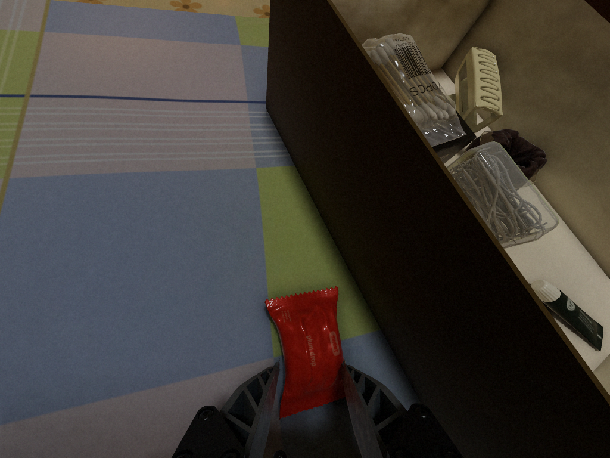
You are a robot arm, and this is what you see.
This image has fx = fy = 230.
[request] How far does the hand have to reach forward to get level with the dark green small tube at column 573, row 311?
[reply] 44 mm in the pointing direction.
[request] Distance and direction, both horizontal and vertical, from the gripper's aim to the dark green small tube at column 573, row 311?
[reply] 222 mm to the right and 10 mm up should do it.
